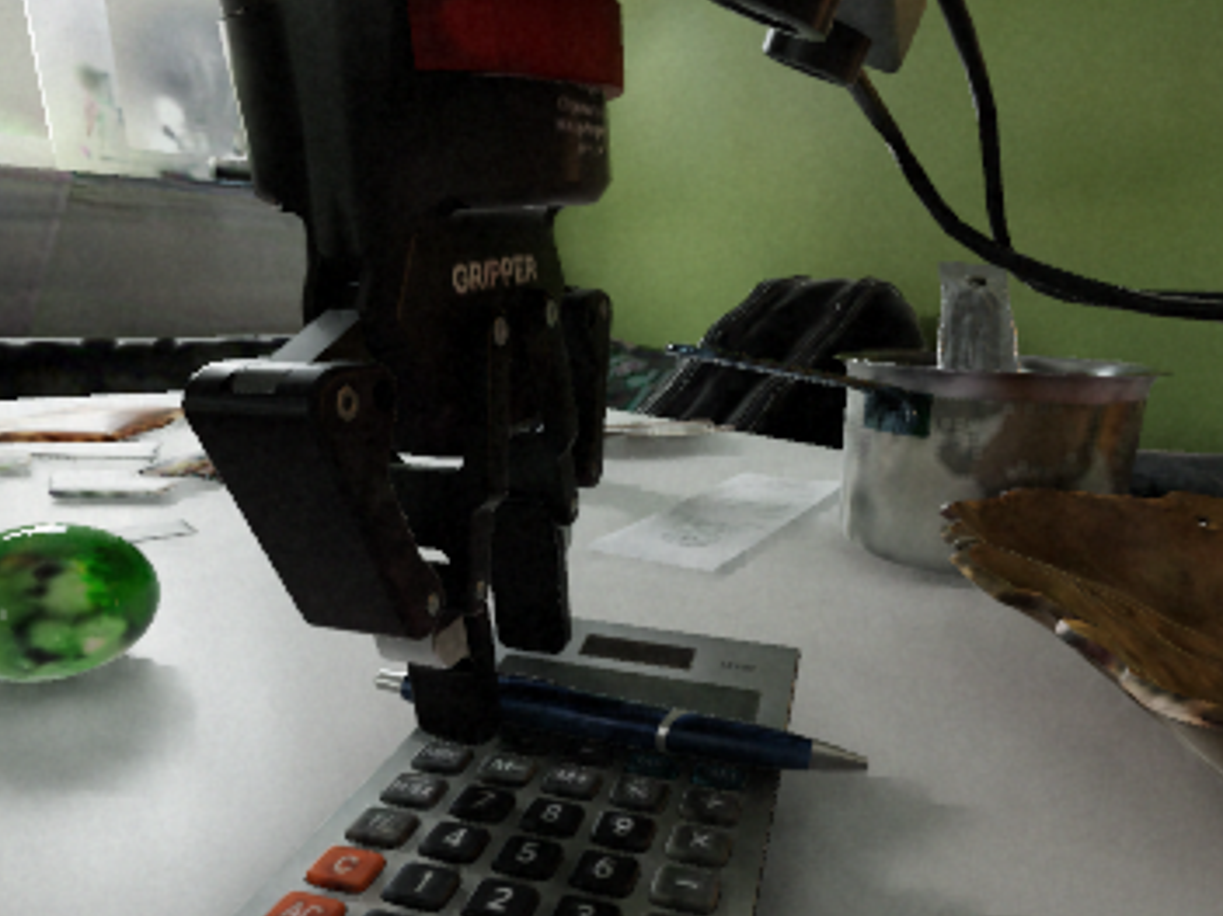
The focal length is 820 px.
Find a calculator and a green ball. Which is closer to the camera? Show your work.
Calculator: at (541, 903), depth ≈ 16.8 cm
Green ball: at (54, 572), depth ≈ 26.9 cm
Depths: 16.8 < 26.9
Closer: calculator
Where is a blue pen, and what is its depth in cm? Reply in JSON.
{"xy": [698, 729], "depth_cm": 21.2}
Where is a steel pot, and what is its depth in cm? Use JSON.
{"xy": [890, 485], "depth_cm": 42.4}
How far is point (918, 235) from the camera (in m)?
1.335
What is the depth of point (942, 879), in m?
0.198
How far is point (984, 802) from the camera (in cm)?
22.9
